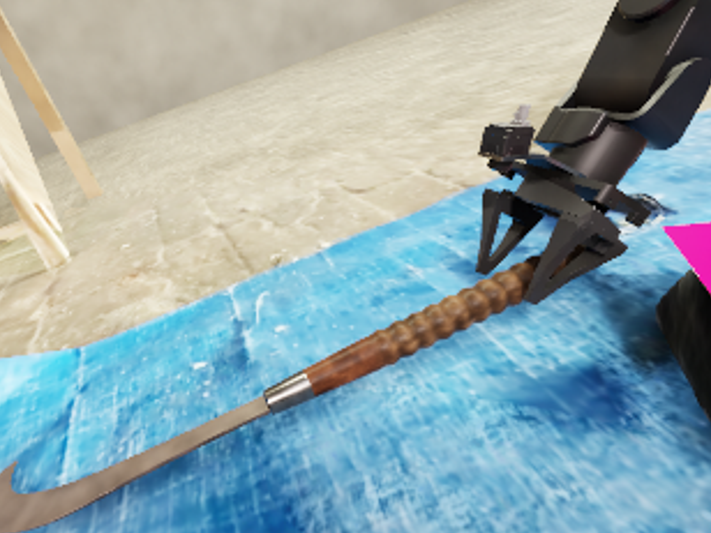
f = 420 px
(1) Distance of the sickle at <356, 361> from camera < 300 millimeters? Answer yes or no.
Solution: No
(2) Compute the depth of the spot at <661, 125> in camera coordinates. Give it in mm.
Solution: 364 millimeters
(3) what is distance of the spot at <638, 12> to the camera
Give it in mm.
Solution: 355 millimeters
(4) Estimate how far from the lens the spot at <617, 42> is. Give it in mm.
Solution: 376 millimeters
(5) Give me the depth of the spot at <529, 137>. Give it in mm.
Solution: 341 millimeters
